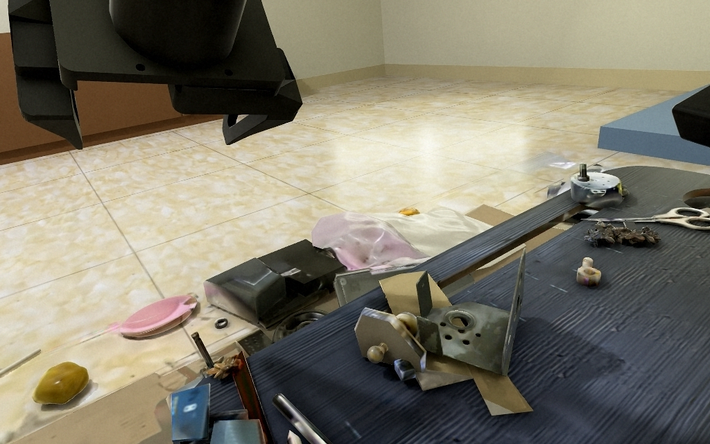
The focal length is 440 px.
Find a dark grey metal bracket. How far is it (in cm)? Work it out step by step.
Location: (495, 329)
Opposite edges: (419, 306), (520, 312)
Size in the image = √((520 − 419)² + (312 − 306)²) = 101 px
Actual size ≈ 6.3 cm
Distance = focal length × actual size ÷ size in the image = 440 × 6.3 ÷ 101 = 27.4 cm
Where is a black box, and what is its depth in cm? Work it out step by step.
Location: (255, 298)
Opposite edges: (225, 309), (335, 258)
Size in the image = √((335 − 225)² + (309 − 258)²) = 121 px
Actual size ≈ 21.5 cm
Distance = focal length × actual size ÷ size in the image = 440 × 21.5 ÷ 121 = 78.2 cm
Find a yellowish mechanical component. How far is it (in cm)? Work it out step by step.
Location: (383, 347)
Opposite edges: (381, 311), (402, 381)
Size in the image = √((402 − 381)² + (381 − 311)²) = 73 px
Actual size ≈ 4.1 cm
Distance = focal length × actual size ÷ size in the image = 440 × 4.1 ÷ 73 = 24.7 cm
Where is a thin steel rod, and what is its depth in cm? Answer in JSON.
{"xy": [299, 418], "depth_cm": 23.3}
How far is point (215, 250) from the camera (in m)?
1.017
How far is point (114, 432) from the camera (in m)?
0.563
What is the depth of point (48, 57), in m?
0.205
